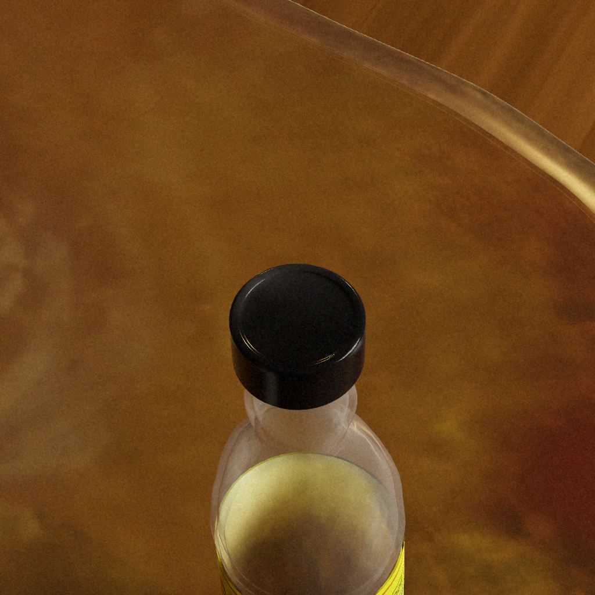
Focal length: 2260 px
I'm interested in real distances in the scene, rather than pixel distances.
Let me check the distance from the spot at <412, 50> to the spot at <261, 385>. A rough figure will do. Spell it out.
One hundred forty-one centimetres.
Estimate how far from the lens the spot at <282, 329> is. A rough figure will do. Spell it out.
Fifty-seven centimetres.
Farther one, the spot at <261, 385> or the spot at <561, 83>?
The spot at <561, 83>.
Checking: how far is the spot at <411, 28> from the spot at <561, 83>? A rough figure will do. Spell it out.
Fourteen centimetres.
